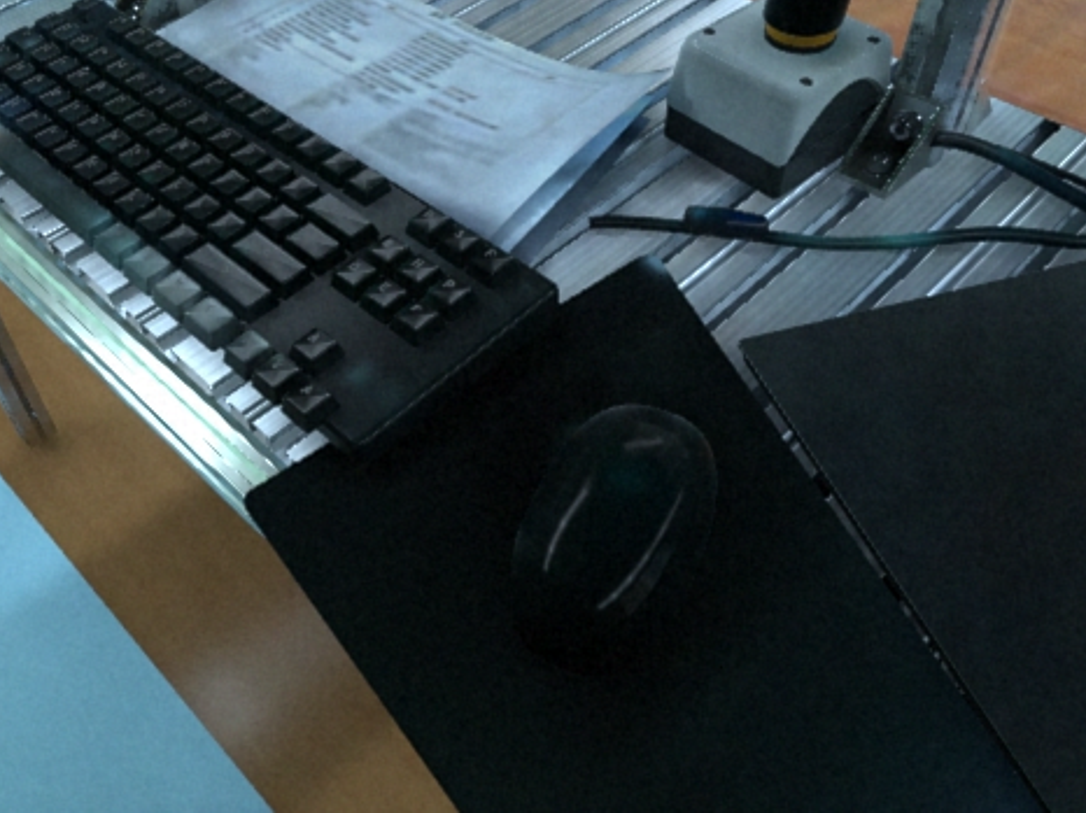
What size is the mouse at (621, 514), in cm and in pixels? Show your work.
Actual size ≈ 9.9 cm
Edge pixels: (560, 668), (664, 410)
Size in pixels = √((664 − 560)² + (668 − 410)²) = 278 px
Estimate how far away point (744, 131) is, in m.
0.492
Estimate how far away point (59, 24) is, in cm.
60.0
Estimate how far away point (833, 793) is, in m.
0.311
